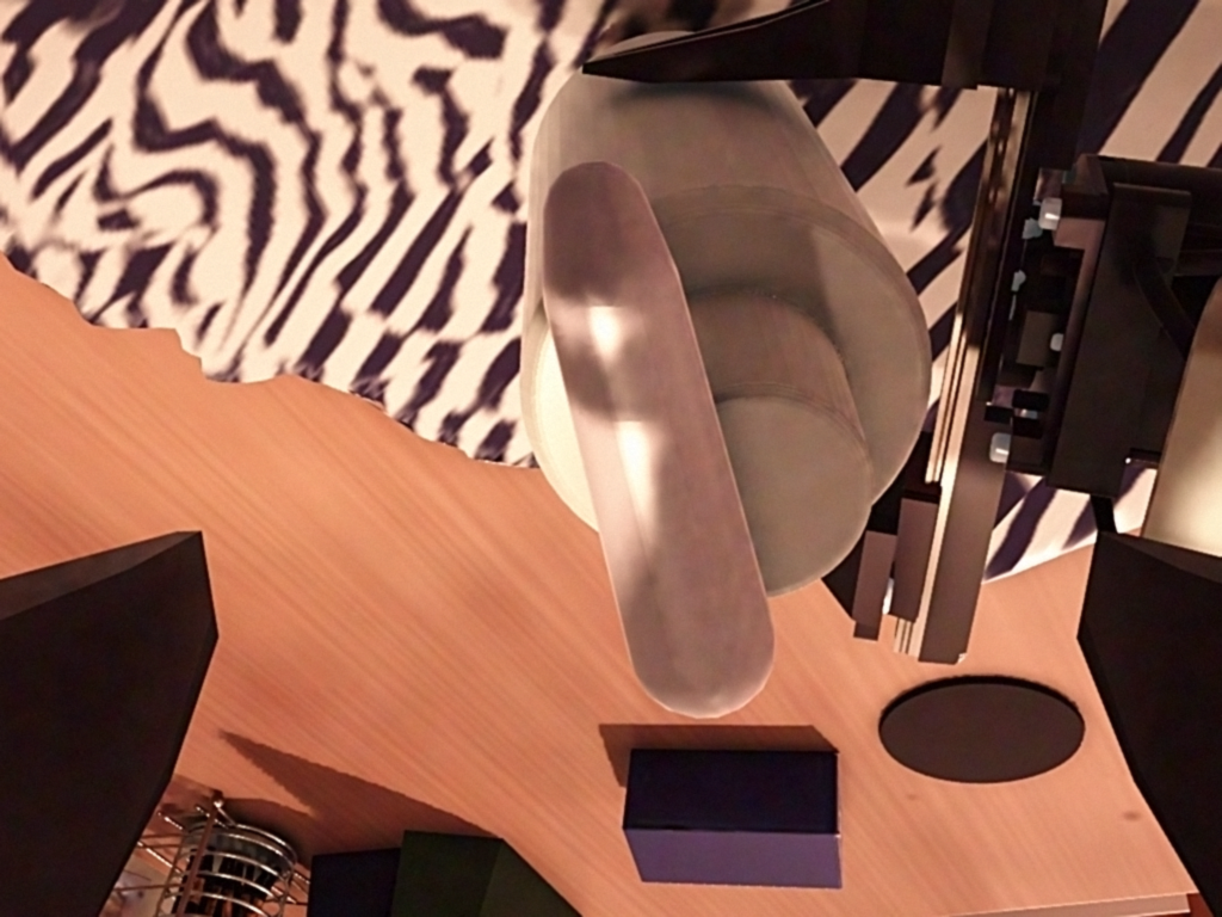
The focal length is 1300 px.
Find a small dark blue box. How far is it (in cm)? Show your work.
Location: (677, 793)
Edges: (622, 818), (842, 819)
Size in pixels = sqrt((842 - 622)**2 + (819 - 818)**2) = 220 px
Actual size ~ 10.6 cm
Distance = focal length * actual size / size in pixels = 1300 * 10.6 / 220 = 62.6 cm
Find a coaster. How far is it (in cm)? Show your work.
Location: (1011, 713)
Edges: (878, 729), (1085, 729)
Size in pixels = 1085 - 878 = 207 px
Actual size ~ 9.3 cm
Distance = focal length * actual size / size in pixels = 1300 * 9.3 / 207 = 58.4 cm
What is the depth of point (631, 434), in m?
0.14
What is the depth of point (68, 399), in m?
0.51
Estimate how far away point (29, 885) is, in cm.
7.9
